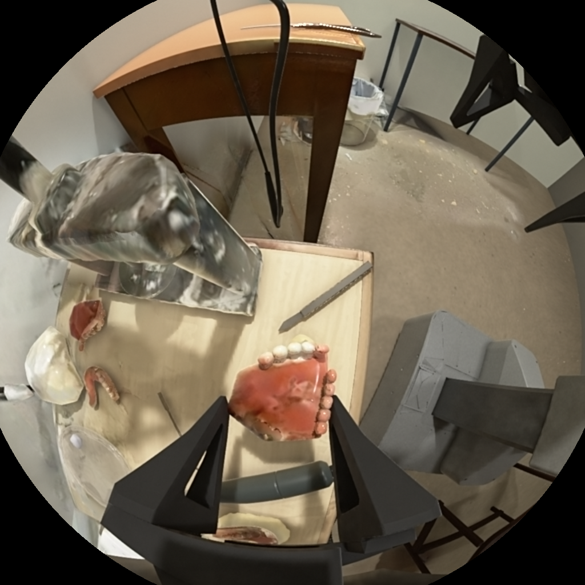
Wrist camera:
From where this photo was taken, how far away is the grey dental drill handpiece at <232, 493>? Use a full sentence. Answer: In camera coordinates, the grey dental drill handpiece at <232, 493> has a depth of 12.1 cm.
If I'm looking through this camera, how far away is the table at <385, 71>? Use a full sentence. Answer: Seen from the camera, the table at <385, 71> lies at a depth of 90.9 cm.
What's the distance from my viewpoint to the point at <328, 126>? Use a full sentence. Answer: From where the picture was taken, the point at <328, 126> is about 25.7 cm away.
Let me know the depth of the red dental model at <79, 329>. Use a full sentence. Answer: Along the camera's viewing axis, the red dental model at <79, 329> is 15.0 cm out.
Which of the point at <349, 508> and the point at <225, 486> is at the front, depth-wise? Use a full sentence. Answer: When the point at <349, 508> and the point at <225, 486> are compared by distance to the camera, the closer is the point at <349, 508>.
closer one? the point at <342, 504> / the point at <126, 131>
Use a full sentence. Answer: Between the point at <342, 504> and the point at <126, 131>, the lens is nearest to the point at <342, 504>.
